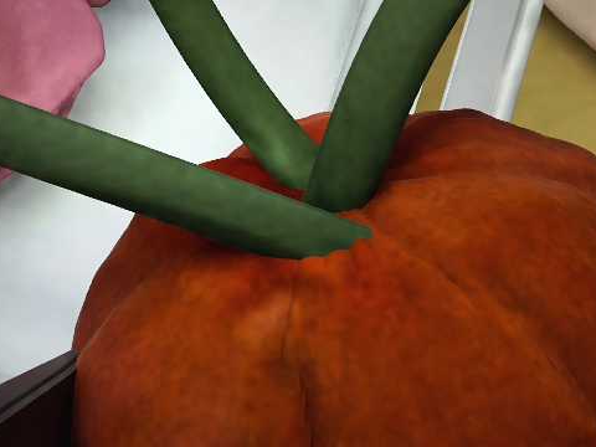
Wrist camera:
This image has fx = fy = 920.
Pixel [365, 47] lies at roughly 90 mm from the camera.
In camera coordinates, pixel [489, 117] has a depth of 110 mm.
Looking through the camera, pixel [80, 66] is about 295 mm away.
The camera sees pixel [139, 82] at a depth of 348 mm.
In camera coordinates, pixel [291, 348] has a depth of 90 mm.
The distance between the lens and pixel [386, 297] is 88 mm.
